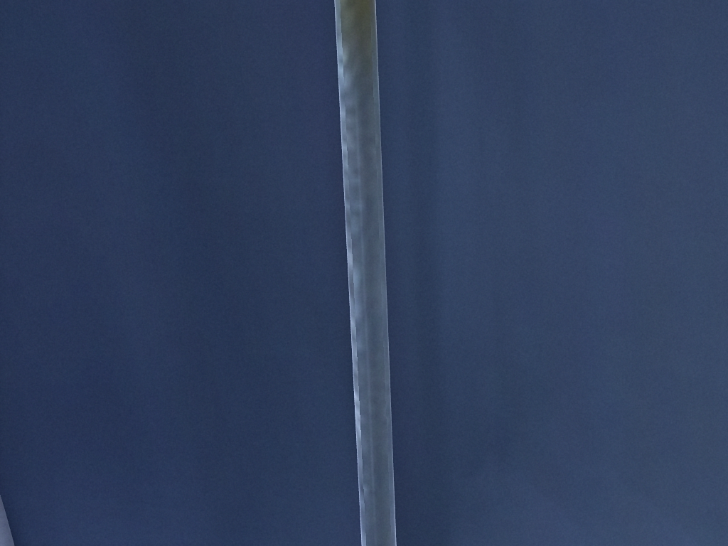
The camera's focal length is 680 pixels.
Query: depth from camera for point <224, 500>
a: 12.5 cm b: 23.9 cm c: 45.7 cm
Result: a
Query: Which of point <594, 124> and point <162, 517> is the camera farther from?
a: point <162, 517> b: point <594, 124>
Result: a
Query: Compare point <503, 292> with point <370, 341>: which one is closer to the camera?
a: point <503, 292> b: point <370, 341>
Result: b
